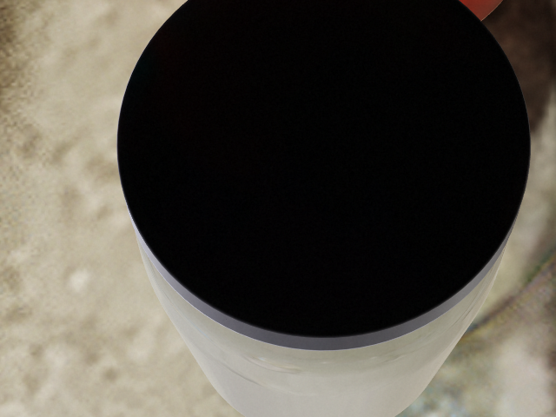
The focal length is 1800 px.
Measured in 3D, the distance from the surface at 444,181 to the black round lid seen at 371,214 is 0.02 m.
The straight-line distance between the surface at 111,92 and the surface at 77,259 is 0.07 m.
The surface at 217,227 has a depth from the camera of 0.49 m.
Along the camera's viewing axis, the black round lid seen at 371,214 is 0.49 m out.
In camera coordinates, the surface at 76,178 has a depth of 0.69 m.
